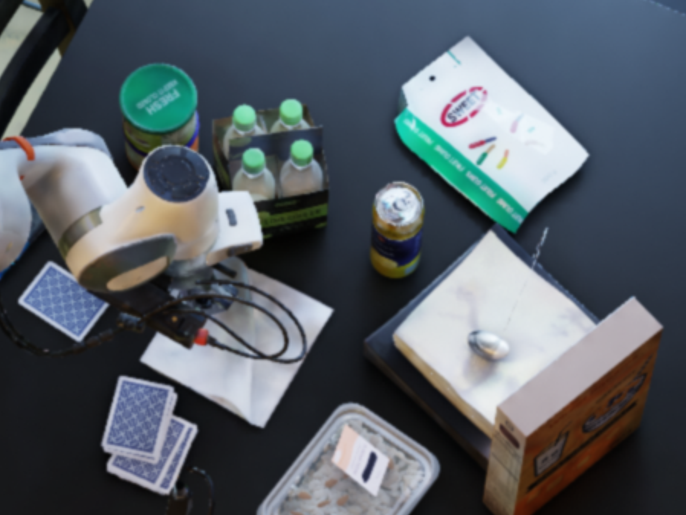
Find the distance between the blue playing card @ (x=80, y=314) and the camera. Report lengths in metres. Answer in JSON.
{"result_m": 4.51}
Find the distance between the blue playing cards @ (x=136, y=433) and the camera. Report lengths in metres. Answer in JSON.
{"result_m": 4.44}
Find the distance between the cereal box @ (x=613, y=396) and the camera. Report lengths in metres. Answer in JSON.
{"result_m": 4.28}
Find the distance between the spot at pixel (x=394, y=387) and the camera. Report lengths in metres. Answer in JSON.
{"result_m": 4.48}
